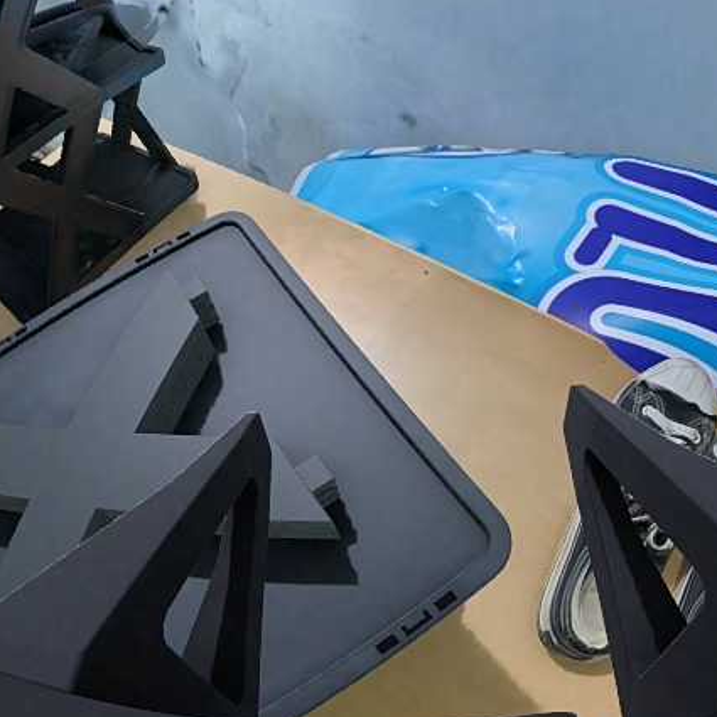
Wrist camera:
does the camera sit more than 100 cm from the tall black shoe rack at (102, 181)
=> No.
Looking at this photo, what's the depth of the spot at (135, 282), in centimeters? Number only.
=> 27.8
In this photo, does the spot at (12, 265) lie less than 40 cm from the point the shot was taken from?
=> No.
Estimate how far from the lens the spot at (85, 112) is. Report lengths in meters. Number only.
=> 0.402
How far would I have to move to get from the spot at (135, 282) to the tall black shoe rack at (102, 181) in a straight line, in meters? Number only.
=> 0.419
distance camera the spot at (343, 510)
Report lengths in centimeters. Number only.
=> 20.7
